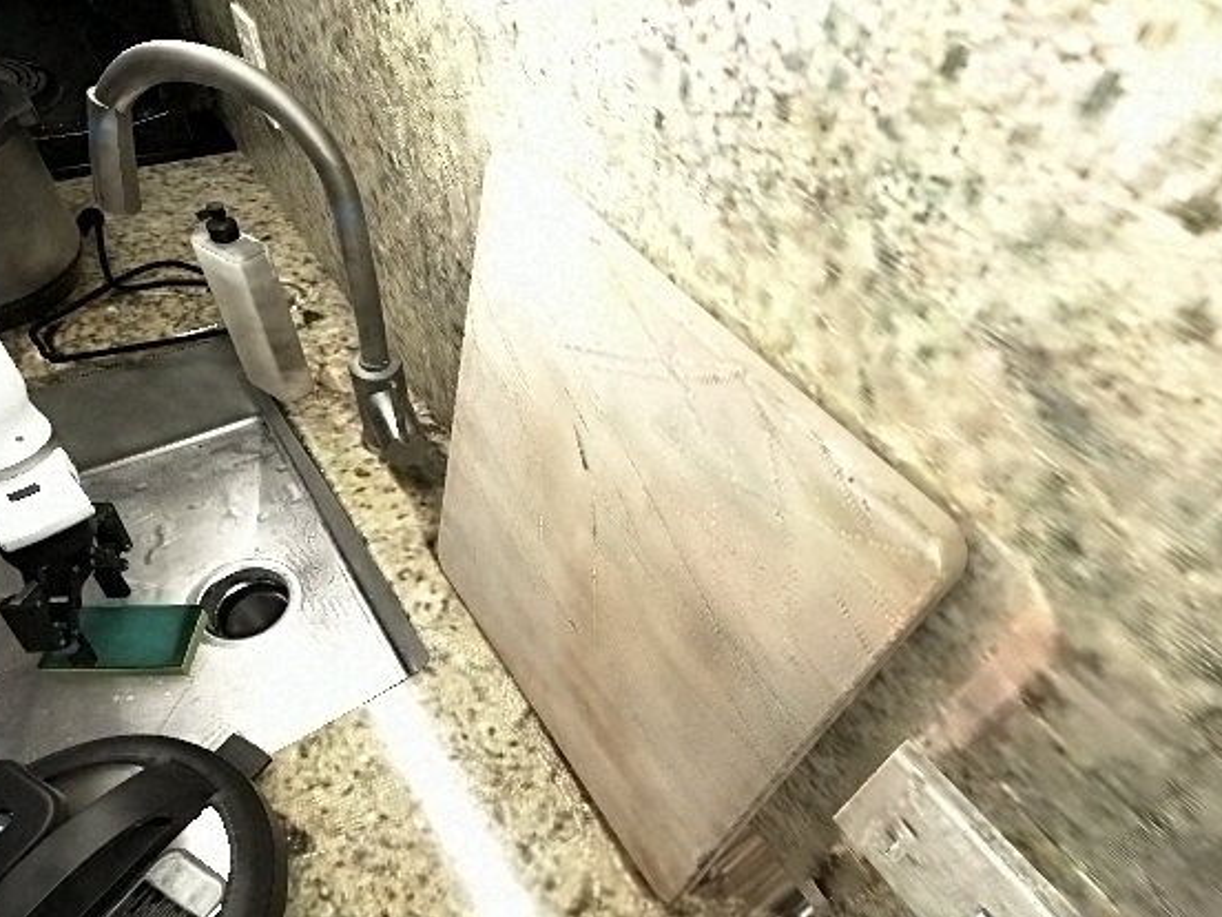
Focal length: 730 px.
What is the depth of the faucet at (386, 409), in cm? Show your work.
Physical size: about 9.7 cm
Edges: (372, 365), (405, 465)
Apparent size = sqrt((405 - 372)^2 + (465 - 365)^2) = 105 px
Distance from the camera = focal length * physical size / apparent size = 730 * 9.7 / 105 = 67.4 cm
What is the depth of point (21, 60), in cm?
107.8
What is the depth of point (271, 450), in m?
0.935
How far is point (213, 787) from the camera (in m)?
0.492
